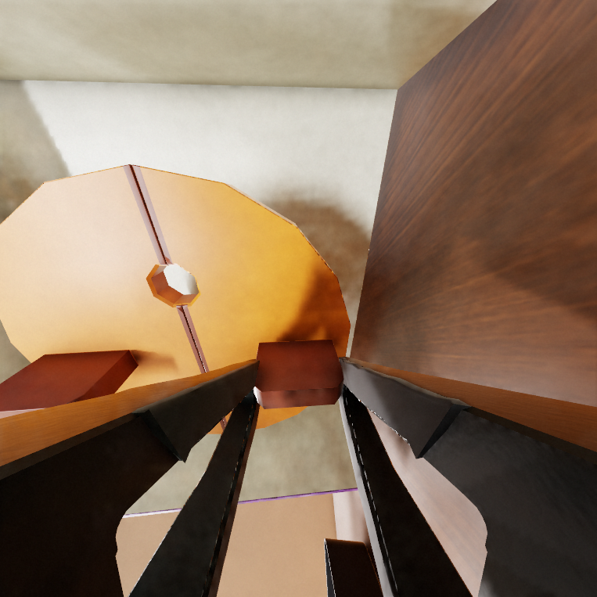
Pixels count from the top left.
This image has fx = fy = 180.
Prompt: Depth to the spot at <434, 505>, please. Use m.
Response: About 0.097 metres.

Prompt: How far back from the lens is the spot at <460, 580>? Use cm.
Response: I'd say 3.5 centimetres.

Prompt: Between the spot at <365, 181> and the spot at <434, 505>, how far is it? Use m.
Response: That's roughly 0.183 metres.

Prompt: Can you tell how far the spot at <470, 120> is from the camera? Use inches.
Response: I'd estimate 2.8 inches.

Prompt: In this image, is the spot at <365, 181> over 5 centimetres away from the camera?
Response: Yes.

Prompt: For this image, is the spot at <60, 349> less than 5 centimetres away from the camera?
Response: No.

